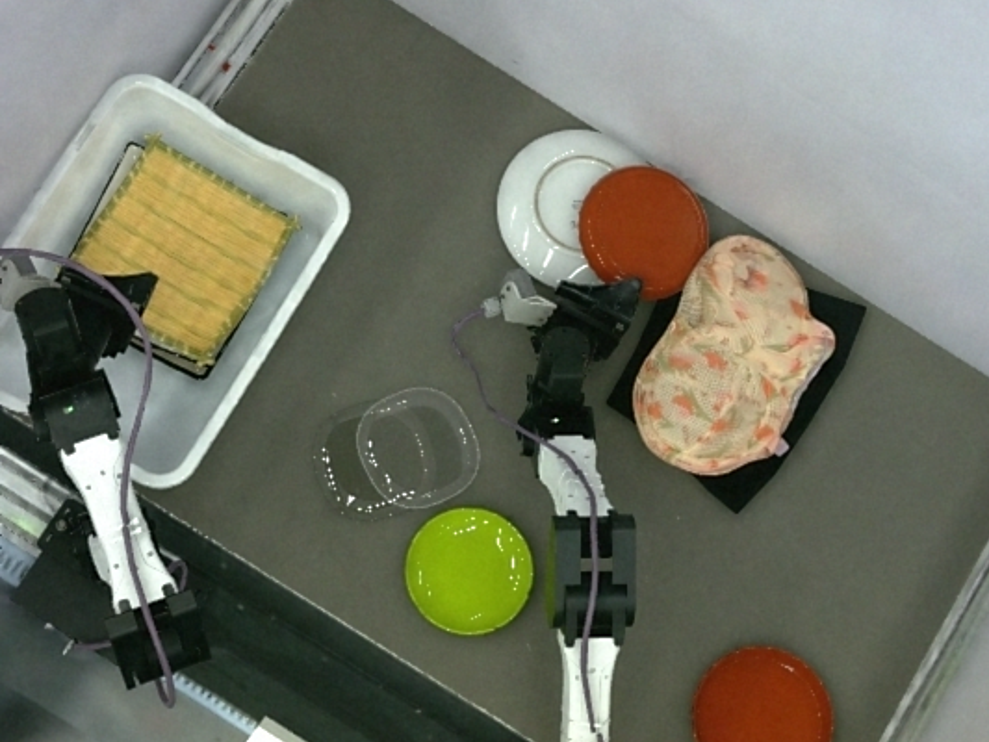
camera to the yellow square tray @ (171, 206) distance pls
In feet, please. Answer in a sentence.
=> The distance between the lens and the yellow square tray @ (171, 206) is 9.2 feet.
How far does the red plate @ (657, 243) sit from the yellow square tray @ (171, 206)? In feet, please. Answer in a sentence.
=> distance from the yellow square tray @ (171, 206) to the red plate @ (657, 243) is roughly 2.0 feet
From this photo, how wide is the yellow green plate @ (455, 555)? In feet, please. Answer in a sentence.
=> The real width of the yellow green plate @ (455, 555) is about 0.5 feet.
